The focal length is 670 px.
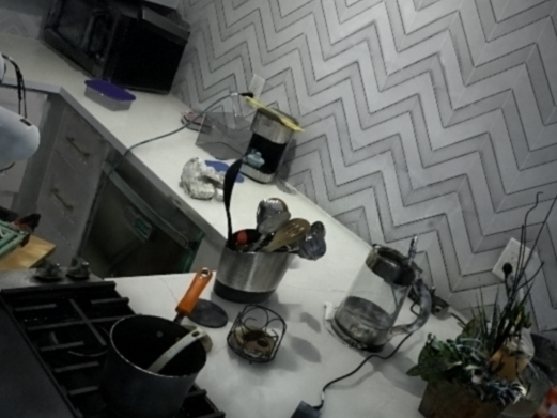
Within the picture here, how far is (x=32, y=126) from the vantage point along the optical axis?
1553mm

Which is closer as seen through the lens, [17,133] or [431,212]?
[17,133]

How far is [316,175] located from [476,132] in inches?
26.62

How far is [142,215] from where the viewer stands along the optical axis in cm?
234.1

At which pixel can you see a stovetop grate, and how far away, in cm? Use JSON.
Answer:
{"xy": [28, 291], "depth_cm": 133.1}

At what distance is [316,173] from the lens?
2.60m

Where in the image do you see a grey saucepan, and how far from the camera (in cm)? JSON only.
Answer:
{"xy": [176, 377], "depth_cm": 107.9}

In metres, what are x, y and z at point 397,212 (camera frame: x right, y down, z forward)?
(0.414, 0.011, 2.338)

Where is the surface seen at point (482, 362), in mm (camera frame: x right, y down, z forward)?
(490, 369, 1605)

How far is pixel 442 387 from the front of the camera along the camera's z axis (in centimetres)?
149.3

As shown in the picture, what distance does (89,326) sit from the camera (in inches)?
51.21

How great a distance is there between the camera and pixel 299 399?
4.628 ft

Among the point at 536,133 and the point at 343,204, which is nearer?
the point at 536,133

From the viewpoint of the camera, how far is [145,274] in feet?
7.61

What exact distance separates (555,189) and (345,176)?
0.78 meters

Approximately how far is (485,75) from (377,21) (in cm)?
48.8

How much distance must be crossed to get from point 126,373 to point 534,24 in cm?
160.5

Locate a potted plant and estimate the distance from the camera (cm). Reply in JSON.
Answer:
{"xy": [453, 383], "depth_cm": 146.8}

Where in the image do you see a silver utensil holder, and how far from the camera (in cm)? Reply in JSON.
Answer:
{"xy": [249, 281], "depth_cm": 164.5}

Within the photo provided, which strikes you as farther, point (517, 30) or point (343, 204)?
point (343, 204)

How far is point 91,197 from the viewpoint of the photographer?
2550 mm
